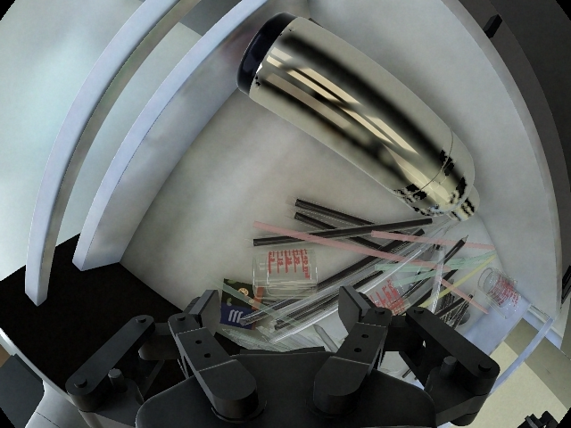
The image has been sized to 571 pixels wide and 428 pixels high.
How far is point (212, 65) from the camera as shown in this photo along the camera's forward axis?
5.38 inches

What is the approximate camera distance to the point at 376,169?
15.0cm

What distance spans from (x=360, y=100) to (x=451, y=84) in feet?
0.241

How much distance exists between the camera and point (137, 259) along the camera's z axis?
21.1 cm

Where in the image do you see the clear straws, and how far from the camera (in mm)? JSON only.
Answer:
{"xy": [434, 292], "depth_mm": 207}

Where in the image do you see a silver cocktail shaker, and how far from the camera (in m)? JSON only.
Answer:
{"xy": [281, 59], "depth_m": 0.112}

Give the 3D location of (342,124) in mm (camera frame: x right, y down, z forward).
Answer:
(33, -53, 130)

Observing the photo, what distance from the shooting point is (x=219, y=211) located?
0.670ft

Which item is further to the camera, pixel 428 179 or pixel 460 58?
pixel 428 179

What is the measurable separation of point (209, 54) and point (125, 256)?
208 millimetres

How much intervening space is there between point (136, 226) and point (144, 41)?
0.177 meters

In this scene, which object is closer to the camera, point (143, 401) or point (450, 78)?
point (143, 401)

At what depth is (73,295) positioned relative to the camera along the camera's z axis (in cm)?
13.7

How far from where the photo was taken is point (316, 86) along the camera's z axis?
11.8cm

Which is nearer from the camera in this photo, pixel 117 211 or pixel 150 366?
pixel 150 366

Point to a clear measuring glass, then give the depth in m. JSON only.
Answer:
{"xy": [285, 283], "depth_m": 0.181}

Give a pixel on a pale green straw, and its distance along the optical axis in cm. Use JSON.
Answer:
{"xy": [226, 286], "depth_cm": 19.9}

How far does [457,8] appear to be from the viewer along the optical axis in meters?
0.066

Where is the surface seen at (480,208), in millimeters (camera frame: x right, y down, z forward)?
(228, -7, 213)

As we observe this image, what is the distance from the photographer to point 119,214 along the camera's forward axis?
0.166m

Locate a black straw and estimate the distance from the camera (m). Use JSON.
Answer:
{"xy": [317, 225], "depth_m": 0.206}

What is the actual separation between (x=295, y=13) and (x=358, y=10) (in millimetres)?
56
